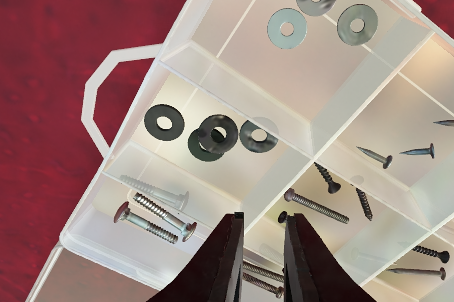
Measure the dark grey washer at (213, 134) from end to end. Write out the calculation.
Physical size ≈ 1.7 cm
Edge pixels: (198, 134), (239, 134)
Size in the image = 239 − 198 = 41 px
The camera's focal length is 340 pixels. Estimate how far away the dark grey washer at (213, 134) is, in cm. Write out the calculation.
Depth = focal length × physical size / size in the image = 340 × 1.7 / 41 = 14.1 cm
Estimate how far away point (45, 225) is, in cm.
17.7
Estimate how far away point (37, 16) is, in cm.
12.5
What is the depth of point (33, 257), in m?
0.189
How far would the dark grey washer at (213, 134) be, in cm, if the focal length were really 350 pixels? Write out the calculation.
Depth = focal length × physical size / size in the image = 350 × 1.7 / 41 = 14.5 cm
